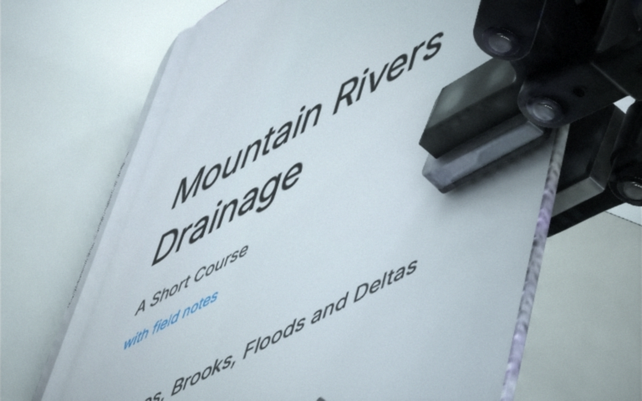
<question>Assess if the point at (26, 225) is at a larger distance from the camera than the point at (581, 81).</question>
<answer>Yep</answer>
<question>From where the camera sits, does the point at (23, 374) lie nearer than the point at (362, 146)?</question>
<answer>Nope</answer>
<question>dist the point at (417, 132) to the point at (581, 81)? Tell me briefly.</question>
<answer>Close to 8.3 centimeters.</answer>
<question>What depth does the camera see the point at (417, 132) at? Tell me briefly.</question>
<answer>Its depth is about 54.3 centimeters.</answer>
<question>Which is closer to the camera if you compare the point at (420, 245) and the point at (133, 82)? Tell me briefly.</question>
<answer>The point at (420, 245) is in front.</answer>
